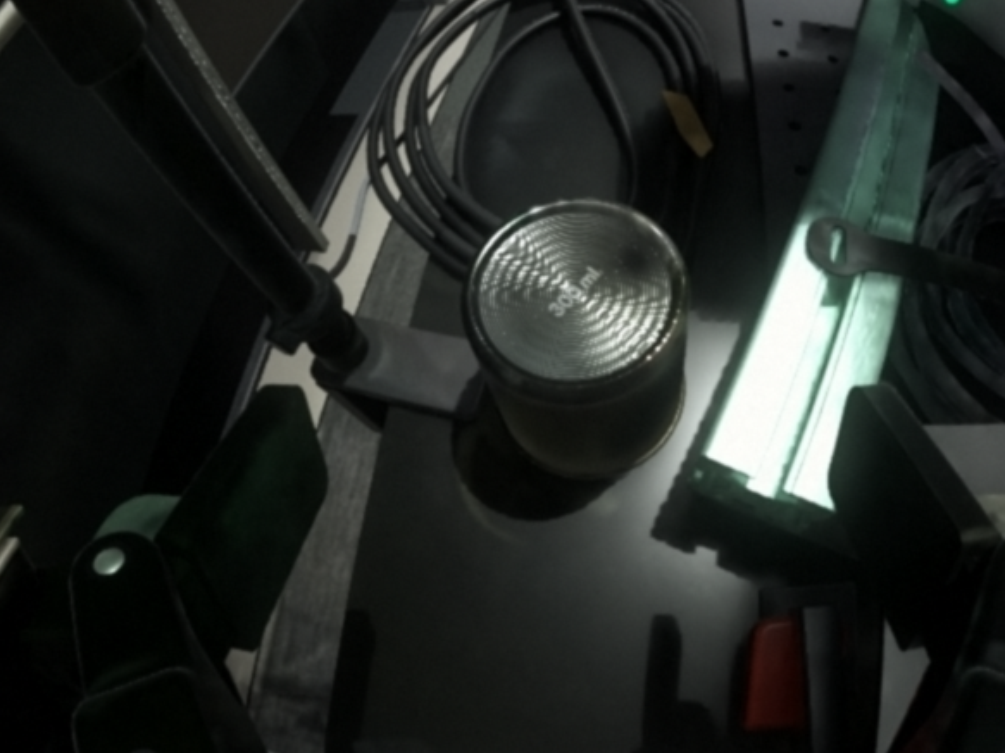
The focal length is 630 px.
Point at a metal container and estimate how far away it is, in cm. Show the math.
Pixel: (616, 374)
Opposite edges: (467, 337), (687, 337)
Apparent size = 687 − 467 = 220 px
True size ≈ 5.4 cm
Depth = focal length × true size ÷ apparent size = 630 × 5.4 ÷ 220 = 15.5 cm
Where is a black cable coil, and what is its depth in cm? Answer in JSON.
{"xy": [667, 9], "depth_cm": 30.0}
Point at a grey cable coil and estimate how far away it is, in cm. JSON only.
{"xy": [959, 202], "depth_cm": 19.9}
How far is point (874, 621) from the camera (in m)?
0.173
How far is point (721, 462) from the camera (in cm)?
15.2
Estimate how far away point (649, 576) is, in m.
0.188
